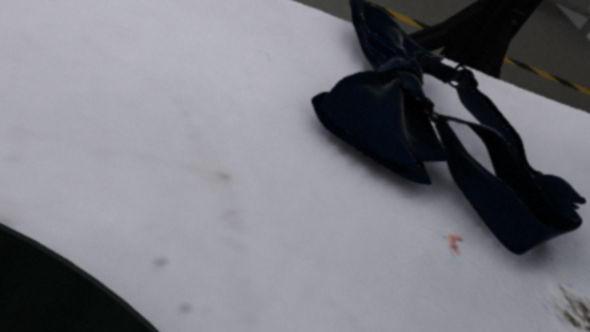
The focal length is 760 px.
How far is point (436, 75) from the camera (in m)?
0.339
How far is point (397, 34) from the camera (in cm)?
35.3
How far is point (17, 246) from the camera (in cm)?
13.1
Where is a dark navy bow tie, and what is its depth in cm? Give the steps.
Position in the image: (400, 104)
Endpoints: (357, 72), (581, 221)
Size in the image = sqrt((581 - 357)**2 + (221 - 72)**2) = 269 px
Physical size ~ 10.4 cm
Depth = focal length * physical size / size in the image = 760 * 10.4 / 269 = 29.4 cm
